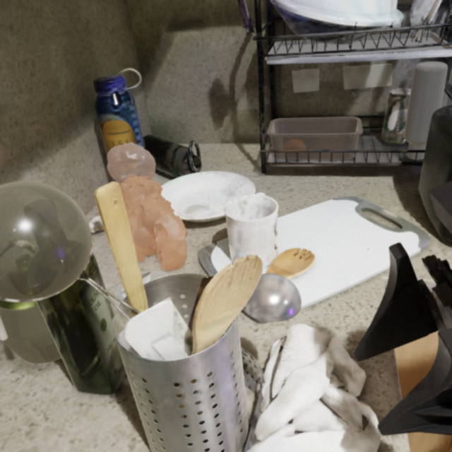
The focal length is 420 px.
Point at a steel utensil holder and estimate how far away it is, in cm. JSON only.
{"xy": [226, 409], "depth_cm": 41.3}
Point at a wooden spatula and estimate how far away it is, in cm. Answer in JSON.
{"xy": [112, 211], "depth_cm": 37.7}
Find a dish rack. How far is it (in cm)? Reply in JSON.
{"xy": [295, 49], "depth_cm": 103.3}
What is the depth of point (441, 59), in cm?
104.0
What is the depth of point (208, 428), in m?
0.409
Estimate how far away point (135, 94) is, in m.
1.206
